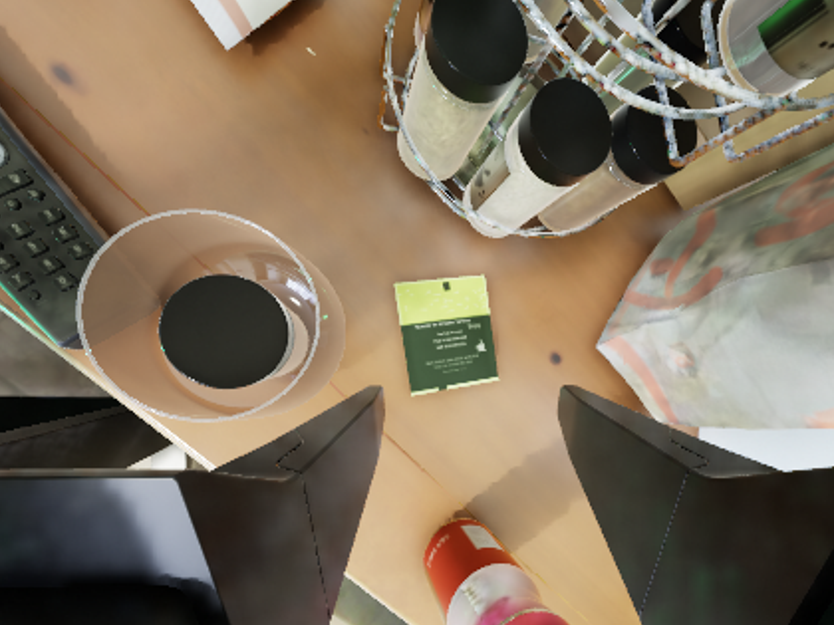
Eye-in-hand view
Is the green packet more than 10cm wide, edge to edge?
no
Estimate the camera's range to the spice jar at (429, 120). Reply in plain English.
Roughly 18cm.
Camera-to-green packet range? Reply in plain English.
25cm.
